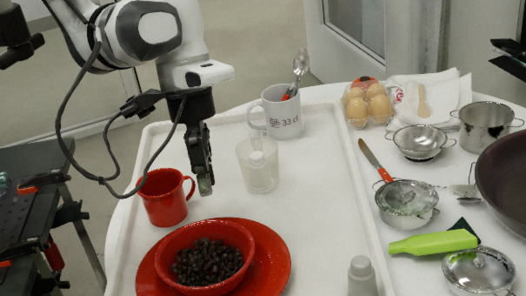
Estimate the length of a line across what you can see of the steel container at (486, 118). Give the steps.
Physical span ≈ 10.3 cm
Edge pixels: (459, 137), (506, 105)
Span in the image = sqrt((506 - 459)^2 + (137 - 105)^2) = 57 px
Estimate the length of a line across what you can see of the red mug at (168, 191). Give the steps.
Physical span ≈ 11.1 cm
Edge pixels: (151, 224), (179, 171)
Span in the image = sqrt((179 - 151)^2 + (224 - 171)^2) = 60 px
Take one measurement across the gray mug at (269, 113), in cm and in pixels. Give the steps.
Physical span ≈ 12.0 cm
Edge pixels: (245, 116), (301, 110)
Span in the image = sqrt((301 - 245)^2 + (116 - 110)^2) = 56 px
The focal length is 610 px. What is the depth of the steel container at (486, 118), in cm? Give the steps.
Depth = focal length * physical span / span in the image = 610 * 10.3 / 57 = 110.2 cm
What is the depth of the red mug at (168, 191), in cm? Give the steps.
Depth = focal length * physical span / span in the image = 610 * 11.1 / 60 = 112.8 cm
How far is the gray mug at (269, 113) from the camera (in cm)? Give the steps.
Depth = focal length * physical span / span in the image = 610 * 12.0 / 56 = 130.7 cm
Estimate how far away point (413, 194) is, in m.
1.033
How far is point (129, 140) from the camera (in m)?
2.902
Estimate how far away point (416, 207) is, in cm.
100.5
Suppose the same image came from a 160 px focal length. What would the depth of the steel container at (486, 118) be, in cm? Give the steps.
Depth = focal length * physical span / span in the image = 160 * 10.3 / 57 = 28.9 cm
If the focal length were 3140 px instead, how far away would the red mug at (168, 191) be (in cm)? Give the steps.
Depth = focal length * physical span / span in the image = 3140 * 11.1 / 60 = 580.9 cm
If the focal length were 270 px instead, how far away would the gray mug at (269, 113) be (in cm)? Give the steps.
Depth = focal length * physical span / span in the image = 270 * 12.0 / 56 = 57.9 cm
